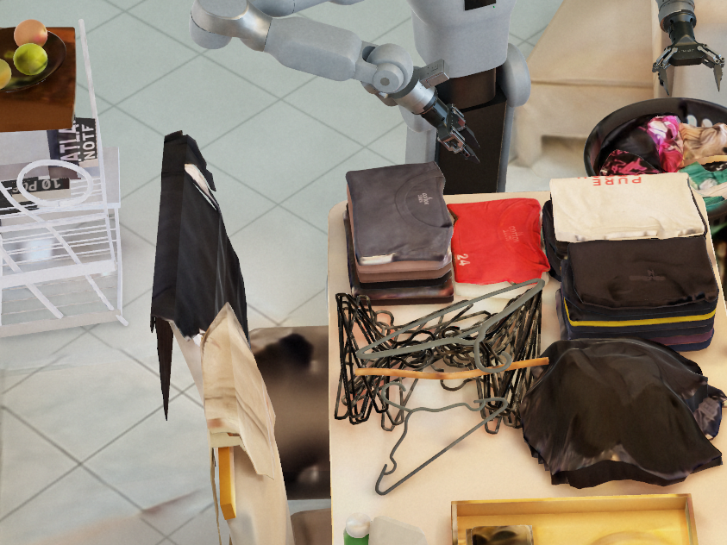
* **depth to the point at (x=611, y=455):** 4.05 metres
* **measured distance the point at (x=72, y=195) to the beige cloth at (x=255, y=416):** 1.83 metres
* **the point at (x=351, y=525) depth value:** 3.86 metres
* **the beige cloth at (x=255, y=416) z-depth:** 4.06 metres
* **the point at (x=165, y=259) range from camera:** 4.32 metres
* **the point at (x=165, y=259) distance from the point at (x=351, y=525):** 0.75 metres
